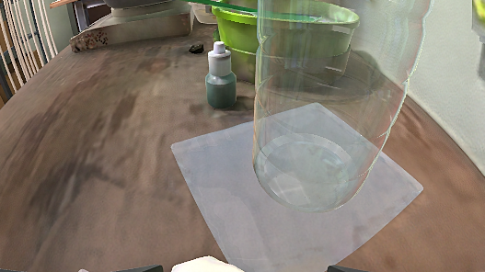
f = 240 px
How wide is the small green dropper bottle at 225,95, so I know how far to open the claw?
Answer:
Around 0.023 m
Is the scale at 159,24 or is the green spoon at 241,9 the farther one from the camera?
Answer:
The scale
